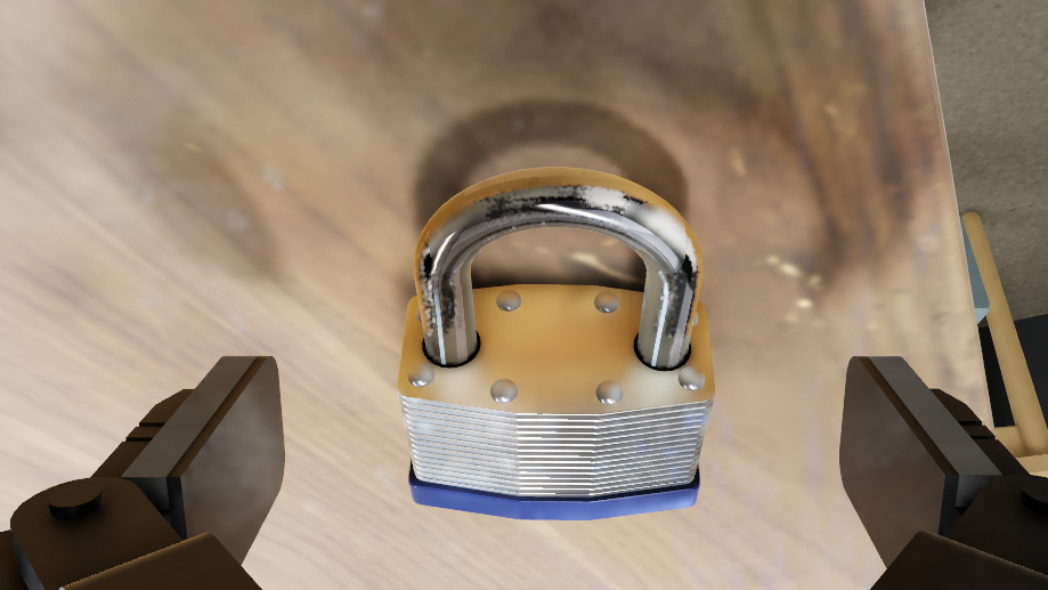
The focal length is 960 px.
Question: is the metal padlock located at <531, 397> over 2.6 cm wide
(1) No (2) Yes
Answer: (2) Yes

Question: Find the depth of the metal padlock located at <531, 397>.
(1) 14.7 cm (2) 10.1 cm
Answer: (1) 14.7 cm

